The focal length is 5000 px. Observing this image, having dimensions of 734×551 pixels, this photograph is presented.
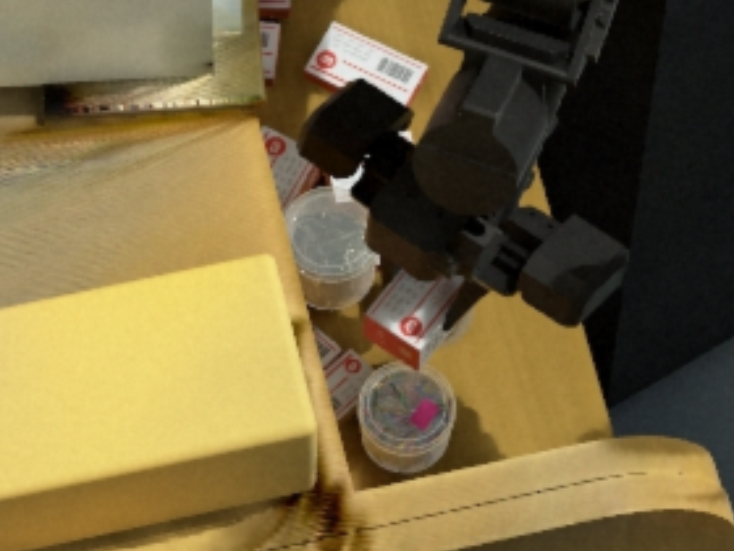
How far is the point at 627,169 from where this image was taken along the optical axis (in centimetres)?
348.7

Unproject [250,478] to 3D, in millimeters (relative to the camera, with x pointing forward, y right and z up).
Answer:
(2467, -57, -100)

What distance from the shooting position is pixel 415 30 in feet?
9.763

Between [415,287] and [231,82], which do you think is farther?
[415,287]

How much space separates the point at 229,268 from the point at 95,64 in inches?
6.50

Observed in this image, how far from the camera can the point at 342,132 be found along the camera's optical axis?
2.726 meters

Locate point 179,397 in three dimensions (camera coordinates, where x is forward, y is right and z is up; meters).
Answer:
(2.437, -0.091, -0.059)

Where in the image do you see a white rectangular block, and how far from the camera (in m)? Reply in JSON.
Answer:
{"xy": [155, 9], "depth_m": 2.521}

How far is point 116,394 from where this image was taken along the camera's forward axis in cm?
243.7

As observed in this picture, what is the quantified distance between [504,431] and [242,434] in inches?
18.10

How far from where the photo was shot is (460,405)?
2.874 m

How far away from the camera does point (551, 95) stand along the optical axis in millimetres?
2656

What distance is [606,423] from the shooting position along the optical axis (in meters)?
2.870

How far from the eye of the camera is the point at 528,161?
2605 mm

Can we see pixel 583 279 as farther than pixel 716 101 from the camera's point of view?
No

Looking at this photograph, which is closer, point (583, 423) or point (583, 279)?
point (583, 279)

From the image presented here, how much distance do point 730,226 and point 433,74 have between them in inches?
28.99

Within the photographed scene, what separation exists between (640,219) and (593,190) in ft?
0.186

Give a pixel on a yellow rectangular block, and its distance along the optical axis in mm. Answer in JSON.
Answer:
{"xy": [45, 402], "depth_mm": 2434}
